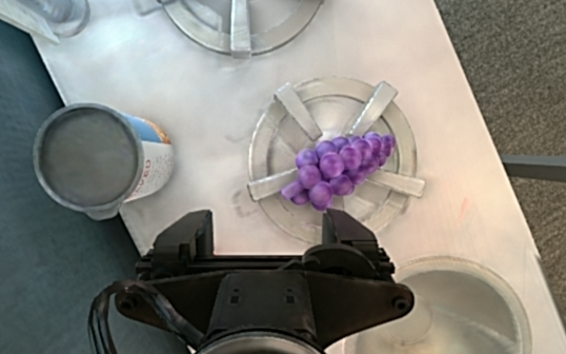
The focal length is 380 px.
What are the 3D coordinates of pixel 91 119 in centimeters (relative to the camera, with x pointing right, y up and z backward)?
(-11.2, 3.3, -21.7)

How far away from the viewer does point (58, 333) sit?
21.4 cm

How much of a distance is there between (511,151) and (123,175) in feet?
2.759

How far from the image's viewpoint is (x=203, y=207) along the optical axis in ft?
0.976

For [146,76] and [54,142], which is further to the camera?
[146,76]

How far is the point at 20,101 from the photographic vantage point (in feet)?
0.940

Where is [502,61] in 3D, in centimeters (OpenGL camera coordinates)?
(46.1, 24.2, -81.1)

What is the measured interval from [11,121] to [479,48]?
84.4cm

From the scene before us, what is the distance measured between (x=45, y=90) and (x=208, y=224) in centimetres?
26.4

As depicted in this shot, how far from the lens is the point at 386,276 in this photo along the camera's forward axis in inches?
5.45

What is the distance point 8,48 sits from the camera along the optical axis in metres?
0.305

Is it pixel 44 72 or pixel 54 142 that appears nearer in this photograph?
pixel 54 142

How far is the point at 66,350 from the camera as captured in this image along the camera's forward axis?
0.704 feet

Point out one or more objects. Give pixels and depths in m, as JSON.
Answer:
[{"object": "tin can", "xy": [126, 157], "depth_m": 0.219}, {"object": "purple grapes", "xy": [335, 177], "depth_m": 0.262}]

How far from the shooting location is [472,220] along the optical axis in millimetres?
308

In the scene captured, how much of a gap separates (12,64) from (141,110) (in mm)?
114

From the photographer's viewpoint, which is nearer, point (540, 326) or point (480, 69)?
point (540, 326)

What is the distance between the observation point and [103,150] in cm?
21.8
